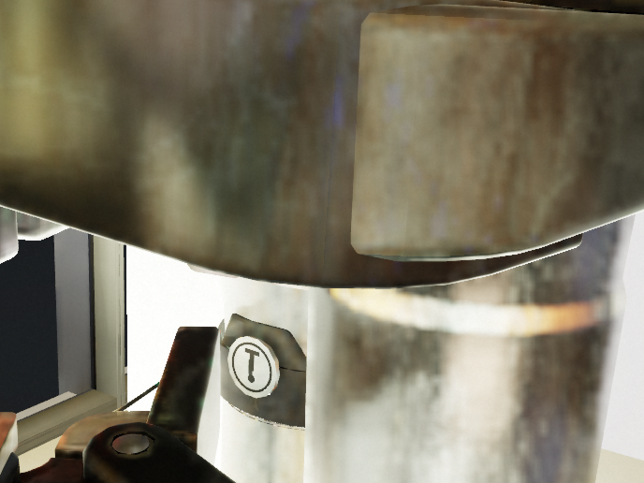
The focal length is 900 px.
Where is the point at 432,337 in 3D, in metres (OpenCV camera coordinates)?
(0.017, 0.014, 0.134)

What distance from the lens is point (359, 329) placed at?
0.14 meters

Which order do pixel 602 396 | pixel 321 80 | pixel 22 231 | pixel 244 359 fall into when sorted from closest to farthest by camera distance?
1. pixel 321 80
2. pixel 602 396
3. pixel 22 231
4. pixel 244 359

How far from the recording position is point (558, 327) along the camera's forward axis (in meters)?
0.13

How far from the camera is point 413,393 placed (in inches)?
5.42

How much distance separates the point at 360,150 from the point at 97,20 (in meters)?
0.02

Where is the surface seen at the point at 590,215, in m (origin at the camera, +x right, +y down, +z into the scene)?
(0.020, -0.002, 0.068)

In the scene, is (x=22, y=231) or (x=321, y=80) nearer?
(x=321, y=80)

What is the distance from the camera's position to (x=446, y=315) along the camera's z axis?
5.25 inches

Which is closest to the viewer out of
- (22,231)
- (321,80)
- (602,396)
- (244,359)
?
(321,80)

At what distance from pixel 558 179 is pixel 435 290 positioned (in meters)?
0.07

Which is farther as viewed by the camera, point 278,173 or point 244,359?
point 244,359

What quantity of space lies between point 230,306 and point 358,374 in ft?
1.17

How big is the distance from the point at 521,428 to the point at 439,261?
85mm

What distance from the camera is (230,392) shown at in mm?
499

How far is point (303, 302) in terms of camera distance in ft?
1.51

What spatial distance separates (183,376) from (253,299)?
13.39 inches

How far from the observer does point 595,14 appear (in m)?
0.06

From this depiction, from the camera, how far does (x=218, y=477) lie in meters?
0.10

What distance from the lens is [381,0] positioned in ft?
0.18

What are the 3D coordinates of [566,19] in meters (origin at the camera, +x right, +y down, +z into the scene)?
(0.016, -0.015, 0.059)
